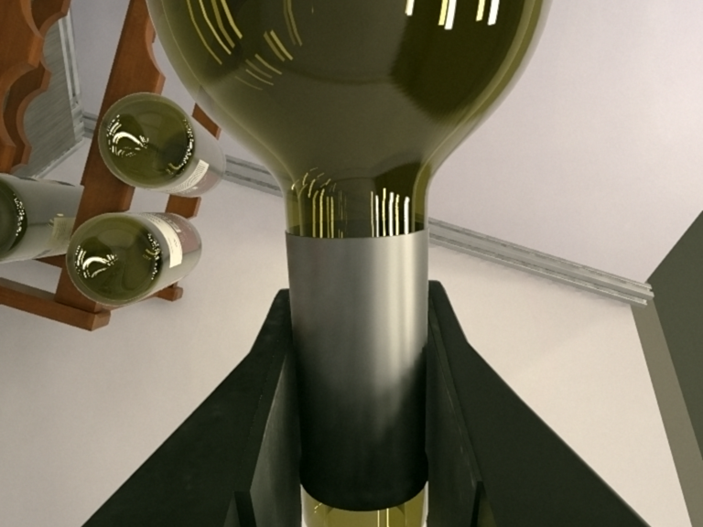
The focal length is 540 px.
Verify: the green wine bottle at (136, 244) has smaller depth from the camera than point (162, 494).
No.
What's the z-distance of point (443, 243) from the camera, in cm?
Approx. 88.6 cm.
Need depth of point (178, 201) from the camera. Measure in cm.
Approx. 67.2 cm.
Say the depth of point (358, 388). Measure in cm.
Approx. 10.4 cm.
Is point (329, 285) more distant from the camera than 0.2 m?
No.
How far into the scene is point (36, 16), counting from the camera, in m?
Approx. 0.661 m.
